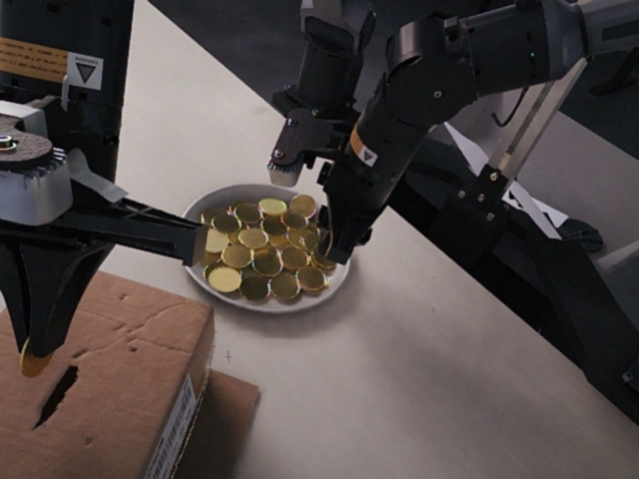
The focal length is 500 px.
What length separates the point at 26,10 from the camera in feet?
0.717

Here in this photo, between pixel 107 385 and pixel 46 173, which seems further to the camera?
pixel 107 385

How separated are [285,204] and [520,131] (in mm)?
307

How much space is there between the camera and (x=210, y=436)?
0.421 meters

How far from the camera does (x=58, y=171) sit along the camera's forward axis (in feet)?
0.598

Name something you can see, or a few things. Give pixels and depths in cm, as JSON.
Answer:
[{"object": "silver metal plate", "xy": [315, 298], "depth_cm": 54.7}, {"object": "gold coin", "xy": [235, 252], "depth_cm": 56.1}]

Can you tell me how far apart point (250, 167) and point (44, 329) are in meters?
0.448

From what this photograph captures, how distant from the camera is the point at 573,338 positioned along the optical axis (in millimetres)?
588

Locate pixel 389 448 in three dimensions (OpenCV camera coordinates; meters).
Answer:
(0.064, 0.189, 0.454)

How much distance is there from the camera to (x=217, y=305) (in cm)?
51.8

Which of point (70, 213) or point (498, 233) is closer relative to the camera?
point (70, 213)

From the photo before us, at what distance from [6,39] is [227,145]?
1.609 feet

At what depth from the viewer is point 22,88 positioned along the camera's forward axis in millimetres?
227

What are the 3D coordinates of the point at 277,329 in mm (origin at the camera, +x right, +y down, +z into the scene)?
(-43, 93, 515)

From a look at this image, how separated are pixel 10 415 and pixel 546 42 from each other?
40.8cm

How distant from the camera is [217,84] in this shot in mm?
819

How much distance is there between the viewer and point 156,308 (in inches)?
14.87

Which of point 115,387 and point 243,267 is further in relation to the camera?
point 243,267
